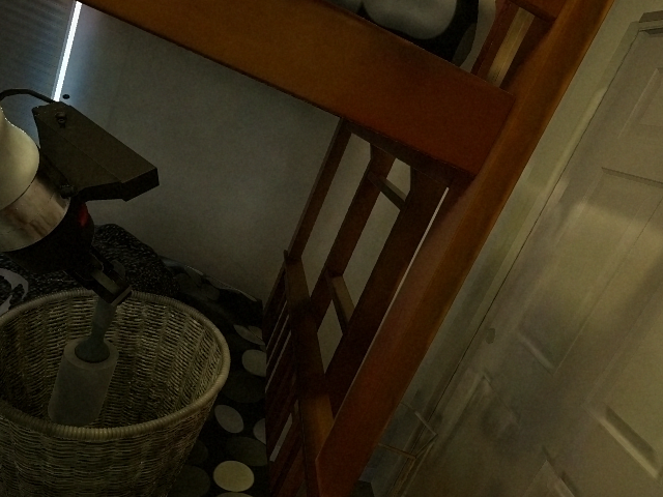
<question>Which is the far one, the point at <183, 481> or the wicker basket at <98, 491>?</question>
<answer>The point at <183, 481> sits farther back.</answer>
<question>The point at <111, 161> vs the point at <479, 216>, which is nearer the lens?</question>
<answer>The point at <111, 161> is closer.</answer>
<question>Looking at this photo, is the point at <148, 30> farther from the camera than the point at <365, 183>? (yes/no)</question>
<answer>no</answer>
<question>Could you check which is nearer to the camera, the point at <17, 254> or the point at <139, 252>?</question>
<answer>The point at <17, 254> is nearer the lens.</answer>
<question>Can you estimate how far the wicker basket at <98, 491> is from the point at <479, 216>?</question>
<answer>Best guess: 521 millimetres.</answer>
<question>What distance separates the point at <183, 481> from the point at <17, 254>?</question>
<answer>Straight line: 487 millimetres.</answer>
